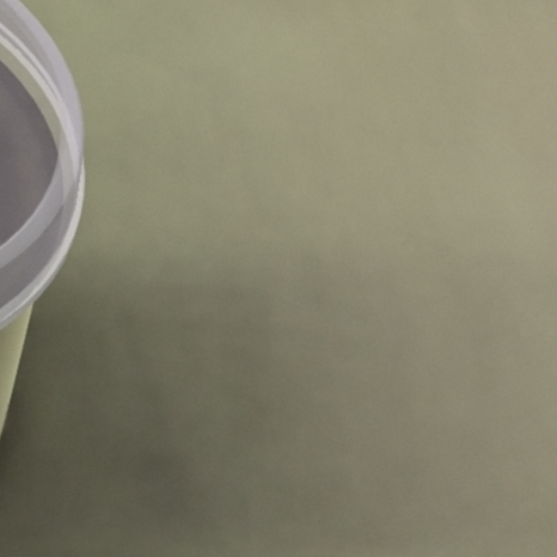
Distance from the spot at column 350, row 521 to the spot at column 519, row 292 in cm? No need to be exact.
Answer:
6 centimeters.
please estimate depth for the spot at column 414, row 150
(Unit: cm) No need to be exact.
Answer:
75 centimeters.
The spot at column 337, row 177 — depth in cm? No need to be exact.
Answer:
74 centimeters.
